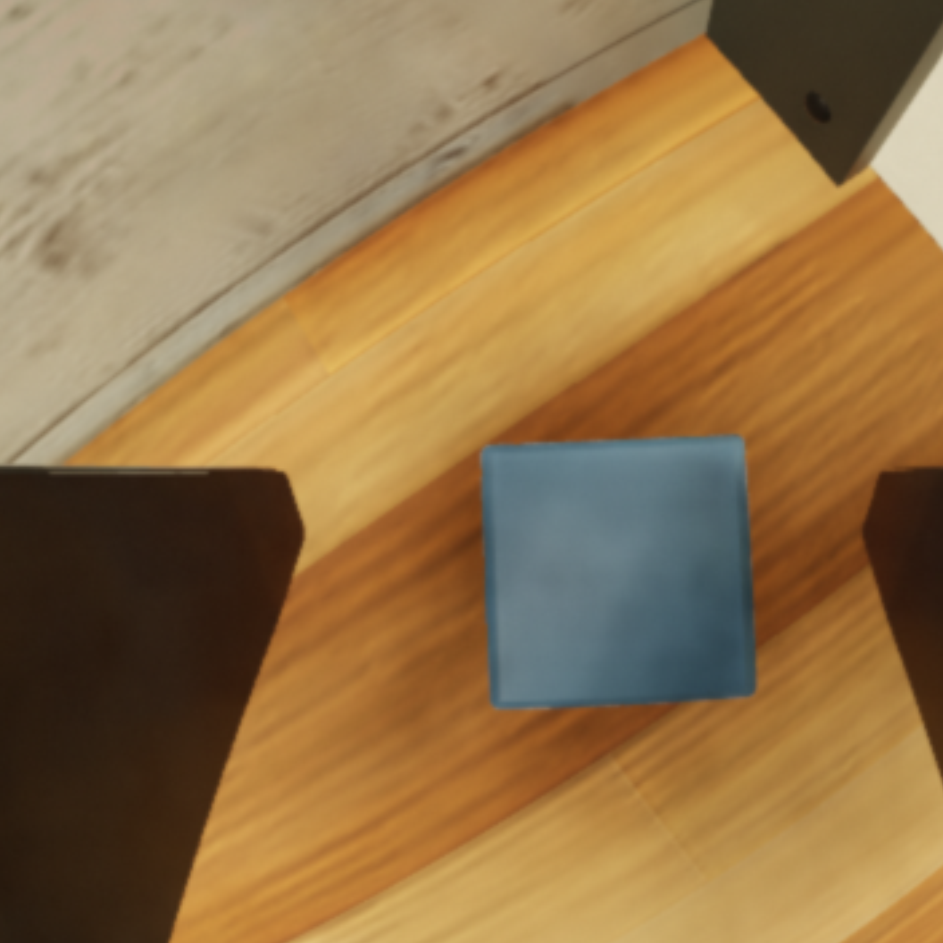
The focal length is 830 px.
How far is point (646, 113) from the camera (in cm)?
16.2
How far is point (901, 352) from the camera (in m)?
0.15
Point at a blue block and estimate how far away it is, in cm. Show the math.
Position in the image: (646, 553)
Edge pixels: (484, 578), (752, 566)
Size in pixels = √((752 − 484)² + (578 − 566)²) = 268 px
Actual size ≈ 2.9 cm
Distance from the camera = focal length × actual size ÷ size in pixels = 830 × 2.9 ÷ 268 = 9.0 cm
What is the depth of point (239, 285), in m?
0.14
